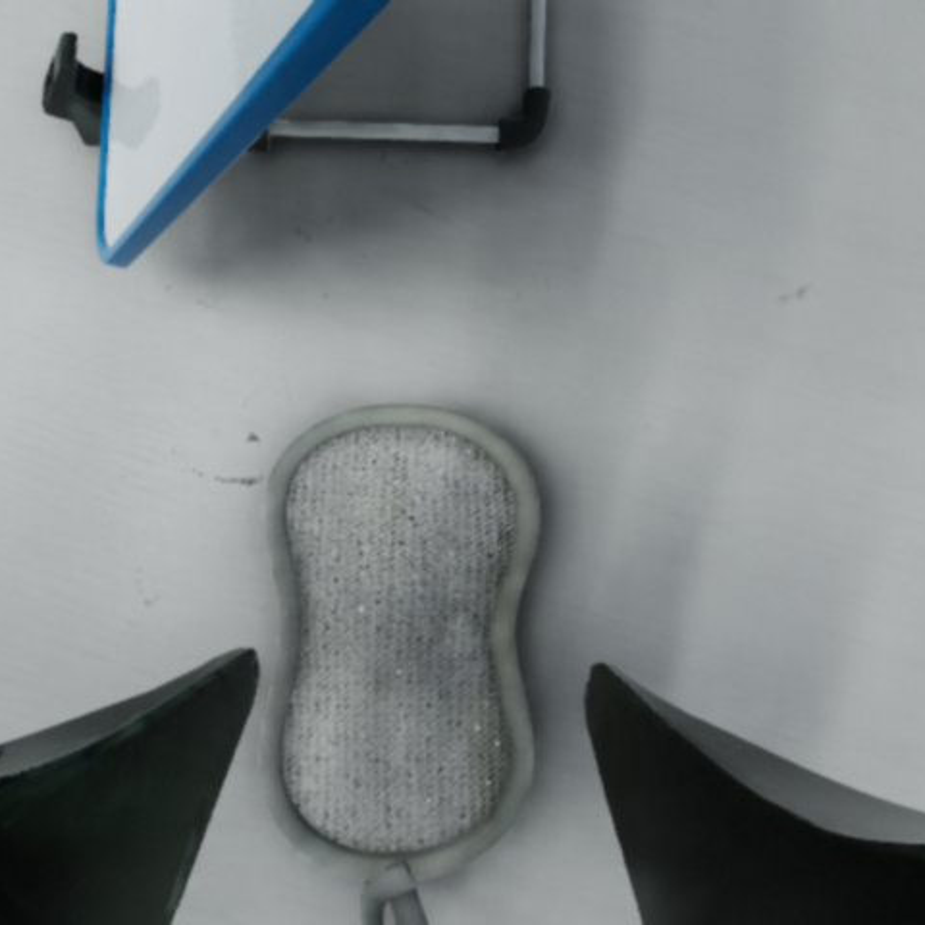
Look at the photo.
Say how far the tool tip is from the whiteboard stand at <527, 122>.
About 179 millimeters from the whiteboard stand at <527, 122>.

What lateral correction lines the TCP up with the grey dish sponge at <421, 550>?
For the grey dish sponge at <421, 550>: 2 millimeters left.

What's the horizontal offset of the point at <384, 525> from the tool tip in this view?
That's 14 millimeters left.

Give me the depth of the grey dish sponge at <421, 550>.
173 millimeters from the camera.

